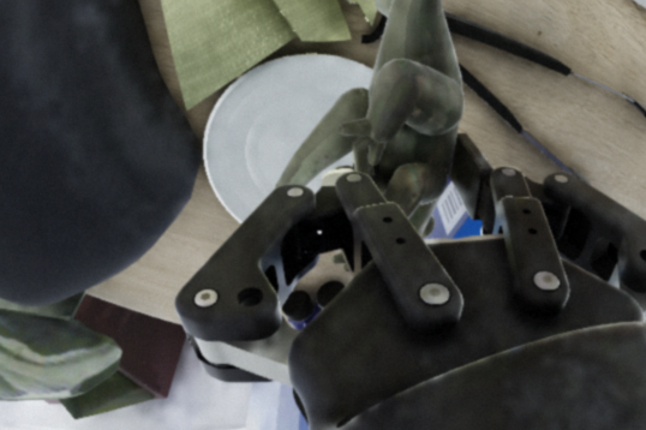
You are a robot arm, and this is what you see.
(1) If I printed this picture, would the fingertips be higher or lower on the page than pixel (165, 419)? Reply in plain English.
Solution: In the picture, the fingertips appear higher than pixel (165, 419).
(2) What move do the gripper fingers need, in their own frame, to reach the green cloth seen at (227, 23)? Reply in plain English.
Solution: Approximately 9.5 cm to the left, 5.1 cm up and 7.1 cm forward.
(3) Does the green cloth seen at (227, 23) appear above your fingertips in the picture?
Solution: Yes.
